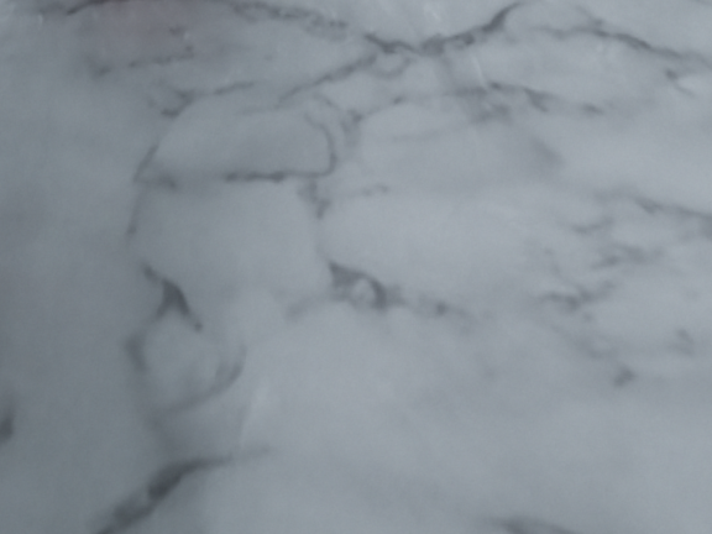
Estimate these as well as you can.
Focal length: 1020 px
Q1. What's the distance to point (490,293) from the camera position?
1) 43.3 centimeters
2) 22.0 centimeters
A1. 2)

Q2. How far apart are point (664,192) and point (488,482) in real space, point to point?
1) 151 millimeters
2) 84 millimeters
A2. 2)

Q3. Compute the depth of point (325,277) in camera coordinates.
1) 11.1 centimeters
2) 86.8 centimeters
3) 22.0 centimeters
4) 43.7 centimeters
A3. 3)

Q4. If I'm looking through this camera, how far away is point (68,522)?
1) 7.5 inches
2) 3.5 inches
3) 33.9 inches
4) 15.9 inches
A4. 1)

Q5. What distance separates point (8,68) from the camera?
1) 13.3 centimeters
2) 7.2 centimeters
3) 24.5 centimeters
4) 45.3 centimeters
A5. 3)

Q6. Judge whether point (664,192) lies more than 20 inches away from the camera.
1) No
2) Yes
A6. 1)

